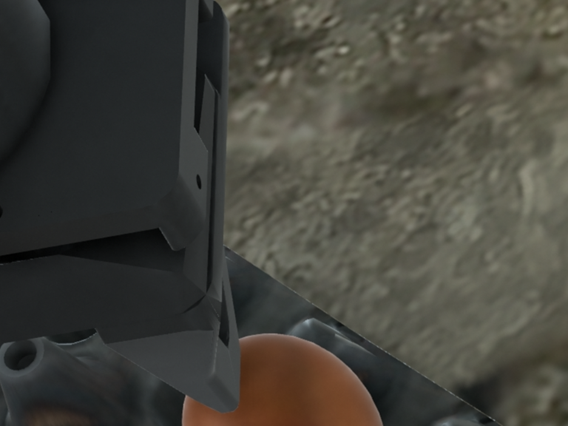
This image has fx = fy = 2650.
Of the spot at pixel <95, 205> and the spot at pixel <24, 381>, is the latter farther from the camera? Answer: Yes.
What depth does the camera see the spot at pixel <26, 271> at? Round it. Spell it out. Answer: Forty-three centimetres.
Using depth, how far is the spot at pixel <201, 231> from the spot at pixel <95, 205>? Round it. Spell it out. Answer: Three centimetres.
